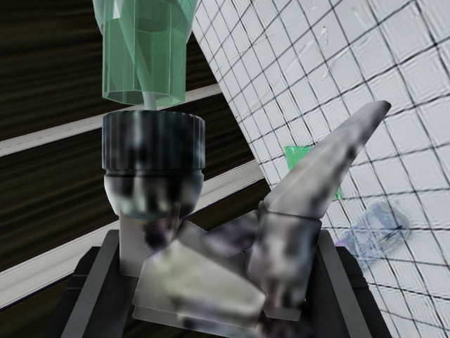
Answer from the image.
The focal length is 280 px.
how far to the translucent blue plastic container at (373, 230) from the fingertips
Roughly 35.9 centimetres.
